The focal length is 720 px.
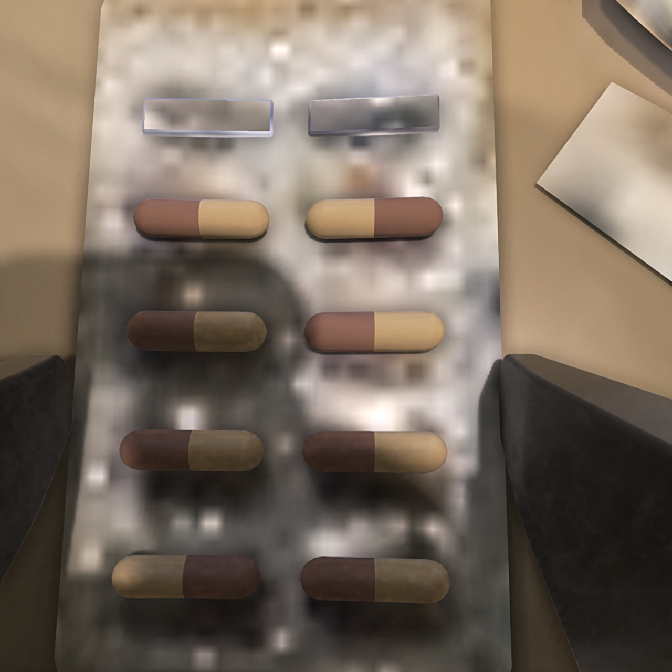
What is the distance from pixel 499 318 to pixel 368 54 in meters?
0.045

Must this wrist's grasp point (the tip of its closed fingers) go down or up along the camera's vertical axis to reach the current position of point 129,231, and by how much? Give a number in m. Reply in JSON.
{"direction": "up", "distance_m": 0.023}

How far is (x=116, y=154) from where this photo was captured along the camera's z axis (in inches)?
4.17

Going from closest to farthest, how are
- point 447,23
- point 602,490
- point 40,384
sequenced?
point 602,490 < point 40,384 < point 447,23

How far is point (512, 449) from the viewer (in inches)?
3.52

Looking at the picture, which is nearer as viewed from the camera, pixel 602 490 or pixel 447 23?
pixel 602 490

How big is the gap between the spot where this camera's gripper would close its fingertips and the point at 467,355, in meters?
0.027

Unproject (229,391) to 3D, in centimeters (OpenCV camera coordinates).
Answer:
(-1.5, 0.8, 10.1)

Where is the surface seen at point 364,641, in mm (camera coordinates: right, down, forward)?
(4, 40, 93)

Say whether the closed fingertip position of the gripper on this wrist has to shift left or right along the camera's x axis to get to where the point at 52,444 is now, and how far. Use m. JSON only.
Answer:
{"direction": "left", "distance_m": 0.028}

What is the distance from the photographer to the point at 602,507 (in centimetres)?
6.6

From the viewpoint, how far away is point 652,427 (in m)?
0.060

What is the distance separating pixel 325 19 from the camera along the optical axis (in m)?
0.109

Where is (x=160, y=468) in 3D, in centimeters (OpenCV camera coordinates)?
(-2.3, 1.8, 9.5)

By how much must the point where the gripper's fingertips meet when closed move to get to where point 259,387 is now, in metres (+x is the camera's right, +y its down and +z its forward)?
(-0.003, -0.001, 0.003)

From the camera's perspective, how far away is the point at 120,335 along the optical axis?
10.2 centimetres

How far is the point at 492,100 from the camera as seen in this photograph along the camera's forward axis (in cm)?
10.4

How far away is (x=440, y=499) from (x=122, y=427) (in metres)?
0.045

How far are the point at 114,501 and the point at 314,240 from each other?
46mm

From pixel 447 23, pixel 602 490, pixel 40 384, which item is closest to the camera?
pixel 602 490

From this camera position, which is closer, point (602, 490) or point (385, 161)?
point (602, 490)

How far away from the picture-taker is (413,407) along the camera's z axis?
0.099 metres

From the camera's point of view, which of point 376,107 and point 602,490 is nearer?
point 602,490

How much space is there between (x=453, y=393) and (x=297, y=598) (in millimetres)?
34

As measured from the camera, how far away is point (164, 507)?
9.8 centimetres

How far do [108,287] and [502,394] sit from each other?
57 mm
